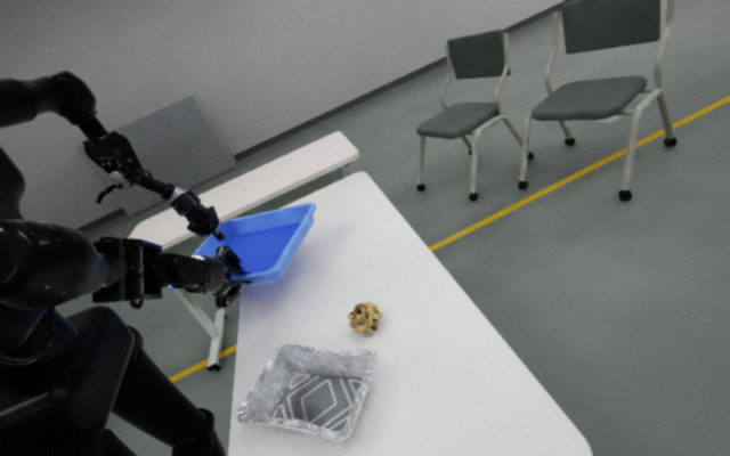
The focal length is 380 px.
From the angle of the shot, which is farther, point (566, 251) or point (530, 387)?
point (566, 251)

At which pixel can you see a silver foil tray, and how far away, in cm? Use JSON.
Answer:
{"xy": [303, 372], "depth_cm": 73.1}

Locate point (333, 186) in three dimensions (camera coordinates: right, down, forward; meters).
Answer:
(-0.120, -0.159, 1.458)

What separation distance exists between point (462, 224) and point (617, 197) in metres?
0.797

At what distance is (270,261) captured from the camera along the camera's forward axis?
0.972 metres

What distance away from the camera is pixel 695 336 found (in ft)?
4.156

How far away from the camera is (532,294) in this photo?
166.0 cm

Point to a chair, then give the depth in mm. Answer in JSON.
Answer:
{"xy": [598, 96], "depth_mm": 1952}

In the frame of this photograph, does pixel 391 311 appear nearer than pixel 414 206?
Yes

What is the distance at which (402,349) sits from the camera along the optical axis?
690 mm

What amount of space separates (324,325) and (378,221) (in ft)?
1.267

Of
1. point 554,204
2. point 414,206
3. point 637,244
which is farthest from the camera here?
point 414,206

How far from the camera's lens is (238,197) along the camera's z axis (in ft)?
5.823

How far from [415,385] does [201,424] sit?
659mm

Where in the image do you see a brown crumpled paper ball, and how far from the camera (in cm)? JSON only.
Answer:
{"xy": [362, 319], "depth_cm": 73.0}

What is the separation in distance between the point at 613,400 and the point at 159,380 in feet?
4.299

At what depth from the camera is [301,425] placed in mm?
578

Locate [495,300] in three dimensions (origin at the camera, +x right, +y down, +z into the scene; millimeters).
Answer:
(585, 324, 1709)

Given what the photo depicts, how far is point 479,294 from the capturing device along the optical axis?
5.815 ft

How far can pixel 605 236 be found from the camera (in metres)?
1.782
